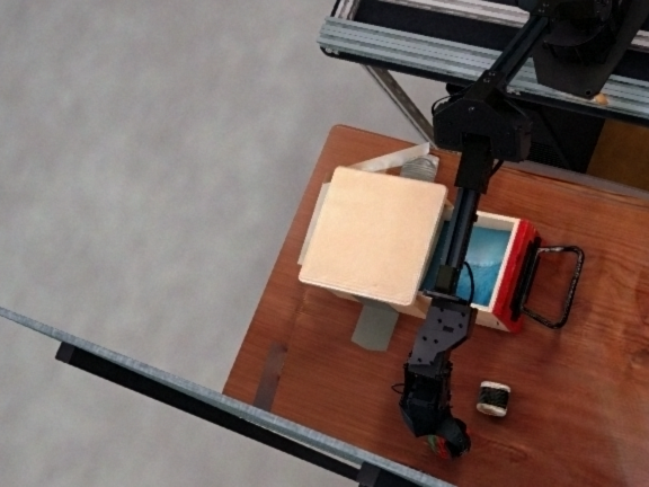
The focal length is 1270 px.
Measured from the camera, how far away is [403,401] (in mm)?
1395

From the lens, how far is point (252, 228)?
8.393 feet

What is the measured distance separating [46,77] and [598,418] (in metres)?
1.815

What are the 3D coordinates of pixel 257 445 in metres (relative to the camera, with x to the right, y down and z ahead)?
(-0.127, 0.382, 2.402)

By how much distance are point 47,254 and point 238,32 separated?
0.629m

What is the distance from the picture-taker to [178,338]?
8.349ft

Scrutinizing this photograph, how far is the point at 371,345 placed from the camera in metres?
1.611

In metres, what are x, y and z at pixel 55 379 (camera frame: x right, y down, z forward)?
(-0.555, 0.281, 2.630)

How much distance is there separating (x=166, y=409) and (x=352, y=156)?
3.193 feet

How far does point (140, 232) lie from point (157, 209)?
0.199 feet

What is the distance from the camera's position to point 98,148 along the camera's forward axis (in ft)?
9.117

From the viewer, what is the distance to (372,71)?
6.235ft

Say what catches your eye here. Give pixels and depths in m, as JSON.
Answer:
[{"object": "wooden drawer box", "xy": [362, 254], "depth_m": 1.539}]

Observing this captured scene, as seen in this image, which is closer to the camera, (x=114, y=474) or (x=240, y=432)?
(x=240, y=432)

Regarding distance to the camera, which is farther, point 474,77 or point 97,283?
point 97,283

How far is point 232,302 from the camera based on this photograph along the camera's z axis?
2522 millimetres

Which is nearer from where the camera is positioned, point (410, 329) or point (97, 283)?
point (410, 329)

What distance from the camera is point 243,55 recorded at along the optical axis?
8.869 ft
